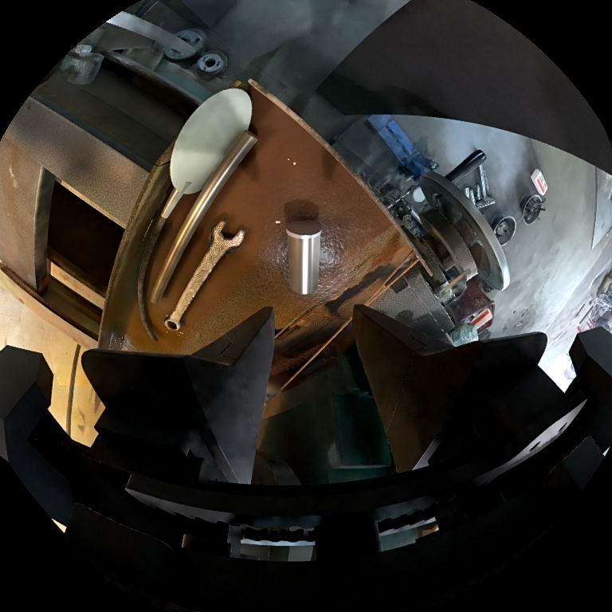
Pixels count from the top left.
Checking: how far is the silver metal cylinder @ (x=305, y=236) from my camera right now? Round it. 13cm
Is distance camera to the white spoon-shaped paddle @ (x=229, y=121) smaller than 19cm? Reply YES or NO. YES
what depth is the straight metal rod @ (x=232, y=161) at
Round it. 11cm
